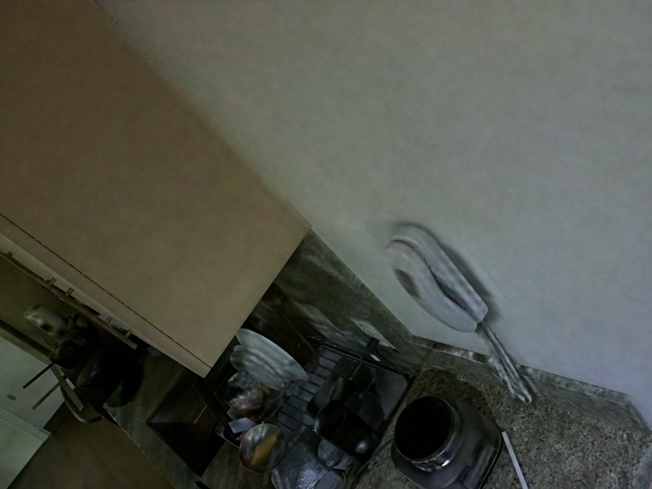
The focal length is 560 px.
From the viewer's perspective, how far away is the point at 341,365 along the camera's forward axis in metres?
1.618

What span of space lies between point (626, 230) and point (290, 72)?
0.396 metres

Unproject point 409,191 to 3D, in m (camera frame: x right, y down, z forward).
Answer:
(0.107, -0.067, 0.720)

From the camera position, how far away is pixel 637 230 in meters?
0.535

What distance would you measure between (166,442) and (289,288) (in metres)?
0.896

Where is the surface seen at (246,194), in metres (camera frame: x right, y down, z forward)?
(-0.132, -0.083, 0.936)

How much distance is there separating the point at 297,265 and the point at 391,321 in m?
0.232

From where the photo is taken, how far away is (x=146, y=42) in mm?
796

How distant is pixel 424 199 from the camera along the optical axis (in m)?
0.714

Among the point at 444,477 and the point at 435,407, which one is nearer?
the point at 444,477

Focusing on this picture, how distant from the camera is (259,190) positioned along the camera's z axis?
949 millimetres

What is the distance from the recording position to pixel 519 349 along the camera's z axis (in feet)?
3.092

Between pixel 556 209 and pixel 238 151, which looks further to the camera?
pixel 238 151

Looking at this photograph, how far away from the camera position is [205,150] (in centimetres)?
88.8

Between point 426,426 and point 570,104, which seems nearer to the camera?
point 570,104

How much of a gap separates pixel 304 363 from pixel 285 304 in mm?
255

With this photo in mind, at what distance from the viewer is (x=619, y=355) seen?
76.0 centimetres
